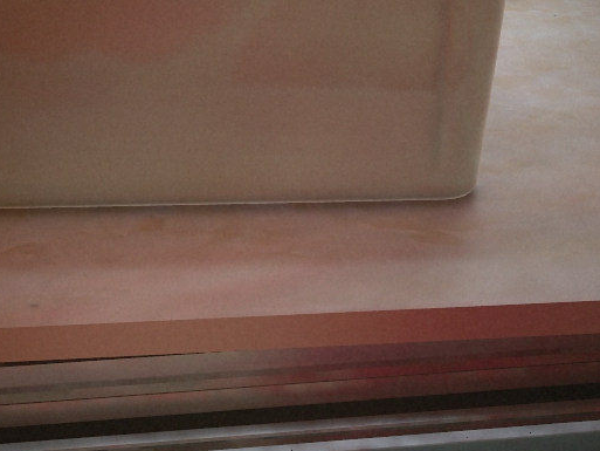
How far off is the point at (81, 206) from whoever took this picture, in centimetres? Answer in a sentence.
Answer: The depth is 84.7 cm.
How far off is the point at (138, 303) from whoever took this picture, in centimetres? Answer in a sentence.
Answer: The depth is 75.3 cm.
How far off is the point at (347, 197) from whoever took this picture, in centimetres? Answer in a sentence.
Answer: The depth is 85.9 cm.
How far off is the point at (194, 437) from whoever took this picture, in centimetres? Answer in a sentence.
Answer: The depth is 74.8 cm.
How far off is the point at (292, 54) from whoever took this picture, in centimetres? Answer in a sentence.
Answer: The depth is 82.1 cm.
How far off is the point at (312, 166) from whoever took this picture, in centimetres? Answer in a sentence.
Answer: The depth is 85.0 cm.
